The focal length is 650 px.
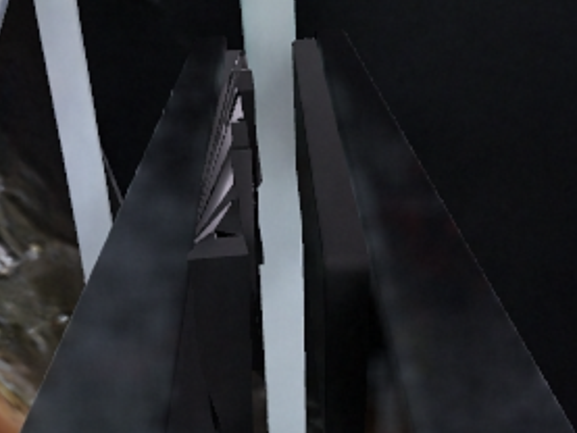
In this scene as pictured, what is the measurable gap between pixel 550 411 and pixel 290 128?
0.198ft

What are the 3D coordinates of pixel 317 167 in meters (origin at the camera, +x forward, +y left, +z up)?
(0.053, -0.002, 0.004)

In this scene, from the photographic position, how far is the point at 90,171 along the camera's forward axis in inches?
4.36

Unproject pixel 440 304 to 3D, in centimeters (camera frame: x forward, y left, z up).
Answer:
(3.8, -0.9, -0.5)

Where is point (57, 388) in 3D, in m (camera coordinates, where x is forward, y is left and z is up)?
(0.033, 0.012, -0.009)

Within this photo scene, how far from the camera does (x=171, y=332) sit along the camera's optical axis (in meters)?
0.04

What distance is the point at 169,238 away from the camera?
4.4 centimetres

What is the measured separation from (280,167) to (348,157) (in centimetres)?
3.8

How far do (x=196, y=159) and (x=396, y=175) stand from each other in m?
0.02

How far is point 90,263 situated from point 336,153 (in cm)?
7.8

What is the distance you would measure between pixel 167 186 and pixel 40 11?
62 millimetres

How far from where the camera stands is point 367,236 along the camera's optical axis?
0.04 meters

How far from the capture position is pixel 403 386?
0.03m

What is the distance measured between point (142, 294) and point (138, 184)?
0.01 meters

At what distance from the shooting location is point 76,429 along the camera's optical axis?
31 mm

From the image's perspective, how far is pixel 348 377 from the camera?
4.8 cm

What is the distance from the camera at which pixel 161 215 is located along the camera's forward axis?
0.05 m

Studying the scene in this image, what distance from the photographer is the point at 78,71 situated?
0.10 m
